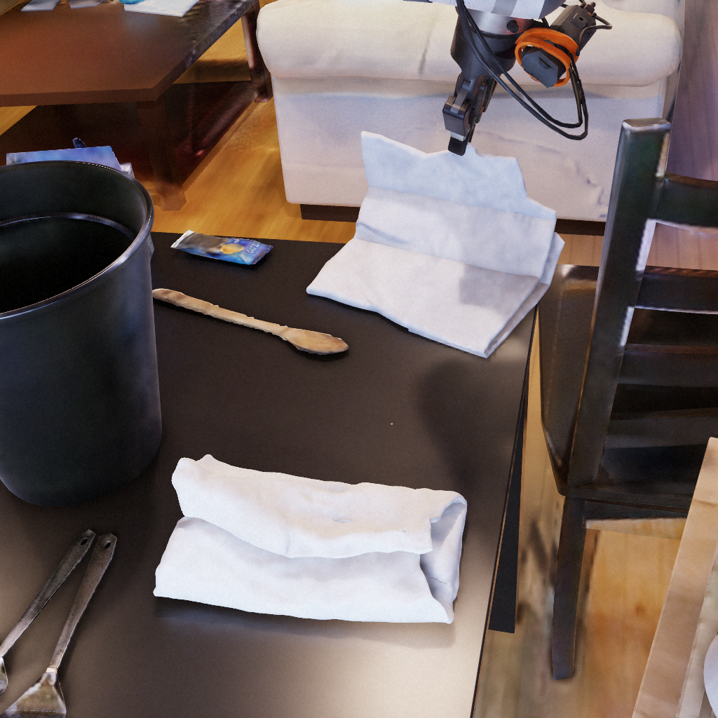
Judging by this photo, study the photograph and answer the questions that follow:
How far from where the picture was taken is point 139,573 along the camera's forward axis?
0.854 m

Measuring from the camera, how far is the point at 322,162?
2.647 meters

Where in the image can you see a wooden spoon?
(296, 336)

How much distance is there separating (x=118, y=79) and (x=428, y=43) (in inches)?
38.75

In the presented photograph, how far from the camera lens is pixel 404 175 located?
1.214m

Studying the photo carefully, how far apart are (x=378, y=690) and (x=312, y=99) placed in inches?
80.72

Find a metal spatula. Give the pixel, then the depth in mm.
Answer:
(48, 685), 753 mm

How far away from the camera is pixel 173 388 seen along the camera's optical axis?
105.8cm

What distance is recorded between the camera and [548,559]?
5.737 ft

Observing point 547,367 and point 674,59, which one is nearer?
point 547,367

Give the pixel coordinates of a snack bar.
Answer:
(186, 242)

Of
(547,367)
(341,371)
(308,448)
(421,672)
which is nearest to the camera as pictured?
(421,672)

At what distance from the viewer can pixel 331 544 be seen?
30.95 inches

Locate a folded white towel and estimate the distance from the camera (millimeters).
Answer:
[296,526], 800 millimeters

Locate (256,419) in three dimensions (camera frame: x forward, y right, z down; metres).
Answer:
(1.006, -0.114, 0.067)

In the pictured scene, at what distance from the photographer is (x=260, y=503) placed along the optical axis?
815 millimetres

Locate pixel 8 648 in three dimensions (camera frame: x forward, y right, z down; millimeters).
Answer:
(778, -301, 248)

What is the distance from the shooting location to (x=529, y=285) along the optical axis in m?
1.121

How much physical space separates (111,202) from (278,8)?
168.8cm

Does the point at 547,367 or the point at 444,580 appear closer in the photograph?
the point at 444,580

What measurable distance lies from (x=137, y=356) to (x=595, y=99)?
1813mm
